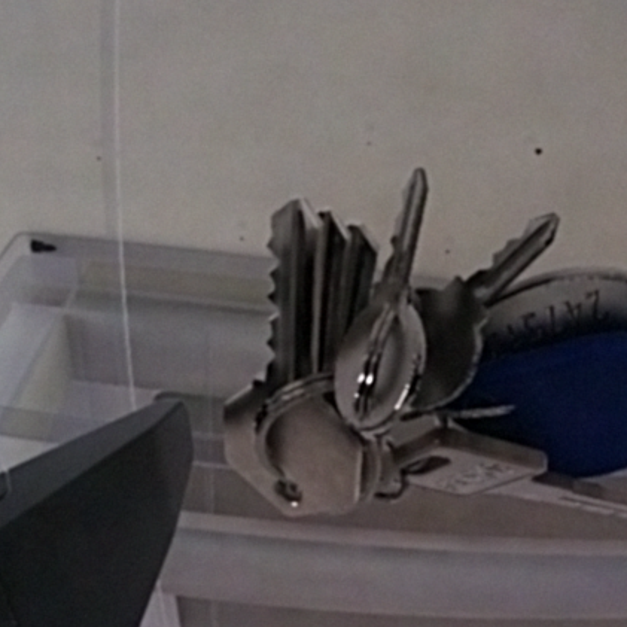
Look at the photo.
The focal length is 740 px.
Between the surface at 6,586 and the surface at 538,219, the lens is nearest to the surface at 6,586.
Between the surface at 174,522 and the surface at 60,535, the lens is nearest to the surface at 60,535.
Between the surface at 29,551 and the surface at 172,472, the lens is nearest to the surface at 29,551.
The camera sees the surface at 626,404 at a depth of 10cm.
